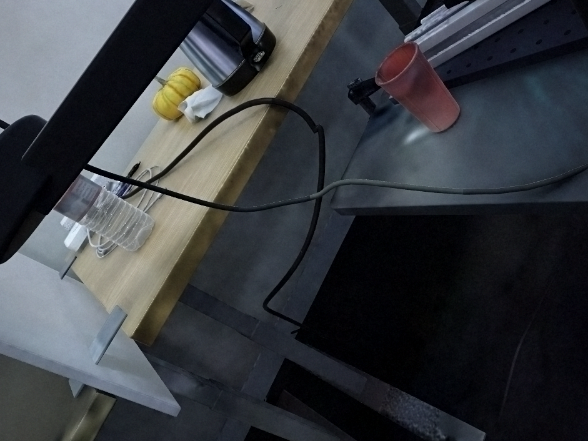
In terms of distance from the camera, does point <363, 12> exceed the black cord seen at <306, 117>? -> yes
What is the depth separation between the red cup seen at <405, 72> and the clear water bottle seen at <102, 203>, the farther of the two? Measure in cm. -> 24.6
Please determine whether point <141, 396> is closer to the camera than the white crumpled tissue seen at <202, 97>. -> yes
What distance separates point <313, 335> from the camera? Measure in cm. -> 157.4
How far off is the white crumpled tissue seen at <202, 97> from the clear water bottle seen at <102, 203>? Measure in cm. -> 31.0
At what distance from the camera does point <170, 105> appear? Measure in cm. -> 101.2
Give me the depth of point <342, 312>. Measure in cm. -> 153.0
Estimate how far from the lens point <458, 401> is. Measure in cm. -> 106.4
